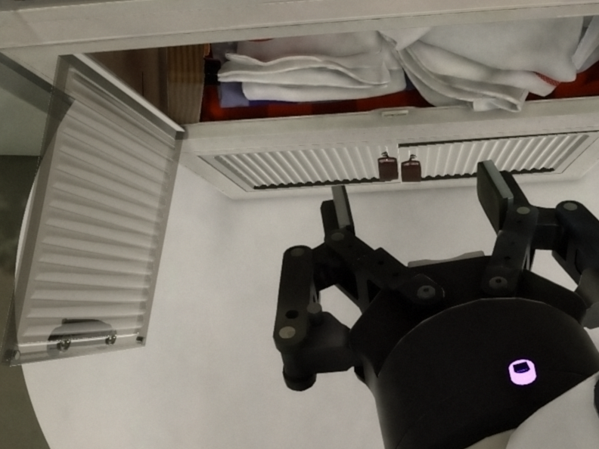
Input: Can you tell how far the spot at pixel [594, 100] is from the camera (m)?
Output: 0.58
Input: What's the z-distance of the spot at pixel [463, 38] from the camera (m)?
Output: 0.58
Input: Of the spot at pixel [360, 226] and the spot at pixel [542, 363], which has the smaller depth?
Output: spot at pixel [542, 363]
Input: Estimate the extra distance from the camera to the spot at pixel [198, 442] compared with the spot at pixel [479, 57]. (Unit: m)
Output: 0.33
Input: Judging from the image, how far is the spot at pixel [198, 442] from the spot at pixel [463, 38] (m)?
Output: 0.62
